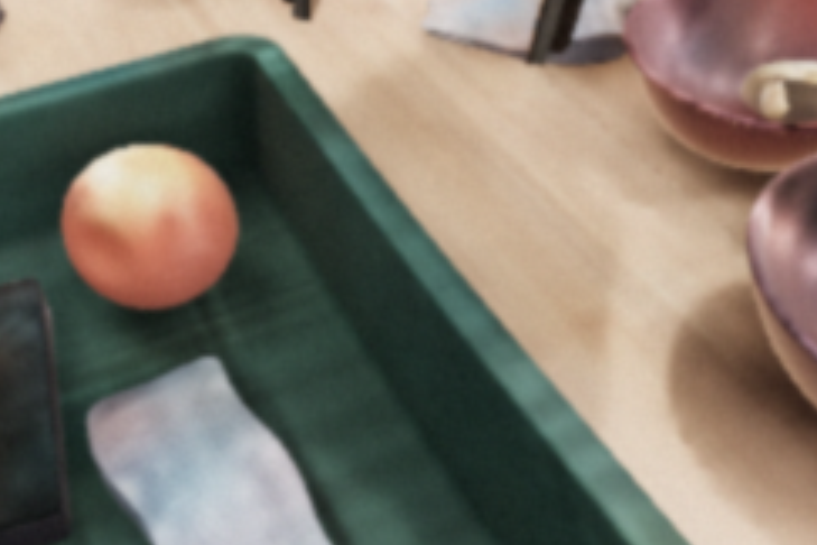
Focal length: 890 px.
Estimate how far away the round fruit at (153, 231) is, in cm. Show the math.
Real size ≈ 7.1 cm
Edge pixels: (87, 165), (207, 285)
Size in pixels = sqrt((207 - 87)^2 + (285 - 165)^2) = 170 px
Depth = focal length * real size / size in pixels = 890 * 7.1 / 170 = 37.2 cm
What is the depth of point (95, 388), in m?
0.378
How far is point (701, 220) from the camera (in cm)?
43.7
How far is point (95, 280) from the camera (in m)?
0.374
